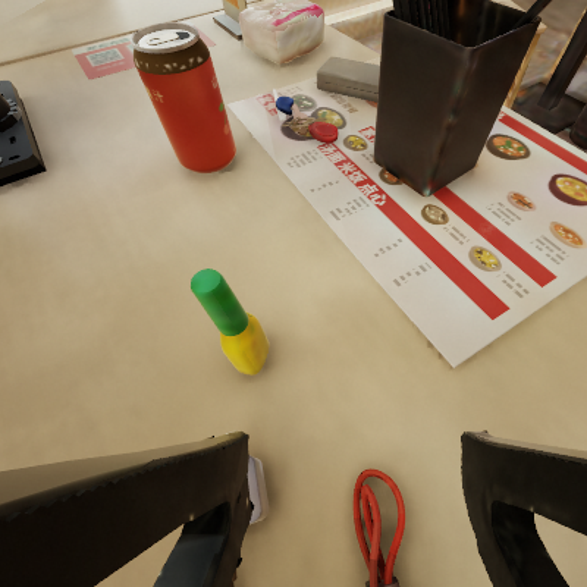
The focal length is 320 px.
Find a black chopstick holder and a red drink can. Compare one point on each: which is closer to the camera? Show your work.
Black chopstick holder: at (429, 87), depth: about 25.1 cm
Red drink can: at (204, 147), depth: about 32.0 cm
Comparison: 25.1 < 32.0
Closer to the camera: black chopstick holder
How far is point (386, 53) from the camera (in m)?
0.27
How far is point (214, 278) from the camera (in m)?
0.15
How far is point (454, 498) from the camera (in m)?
0.19
